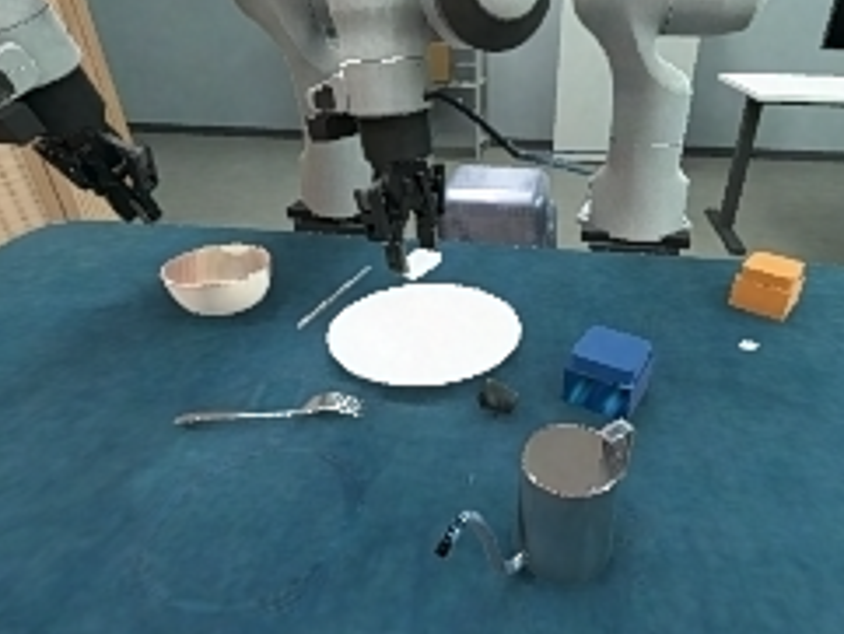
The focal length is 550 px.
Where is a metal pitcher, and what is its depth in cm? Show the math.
Position in the image: (583, 509)
Edges: (519, 567), (547, 427)
Span in pixels = √((547 − 519)² + (567 − 427)²) = 143 px
True span ≈ 9.2 cm
Depth = focal length × true span / span in pixels = 550 × 9.2 / 143 = 35.4 cm
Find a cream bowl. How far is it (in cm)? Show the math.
Position in the image: (211, 271)
Edges: (165, 280), (269, 280)
Span in pixels = 269 − 165 = 104 px
True span ≈ 12.5 cm
Depth = focal length × true span / span in pixels = 550 × 12.5 / 104 = 66.1 cm
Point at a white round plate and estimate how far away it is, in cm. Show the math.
Position in the image: (429, 327)
Edges: (329, 334), (517, 334)
Span in pixels = 517 − 329 = 188 px
True span ≈ 20.4 cm
Depth = focal length × true span / span in pixels = 550 × 20.4 / 188 = 59.7 cm
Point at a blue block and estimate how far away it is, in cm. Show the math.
Position in the image: (600, 376)
Edges: (594, 412), (620, 333)
Span in pixels = √((620 − 594)² + (412 − 333)²) = 83 px
True span ≈ 8.0 cm
Depth = focal length × true span / span in pixels = 550 × 8.0 / 83 = 53.0 cm
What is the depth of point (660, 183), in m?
0.82
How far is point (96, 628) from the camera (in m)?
0.33
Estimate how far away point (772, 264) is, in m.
0.67
